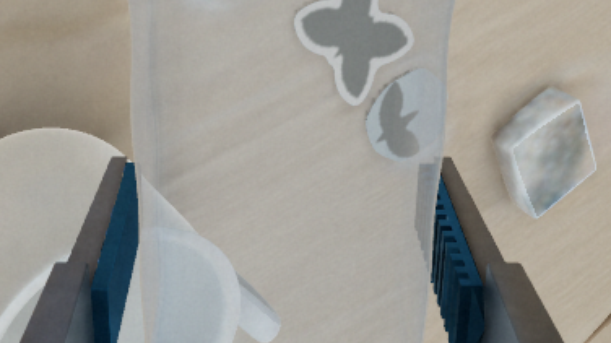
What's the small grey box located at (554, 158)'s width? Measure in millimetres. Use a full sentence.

The small grey box located at (554, 158) measures 59 mm across.

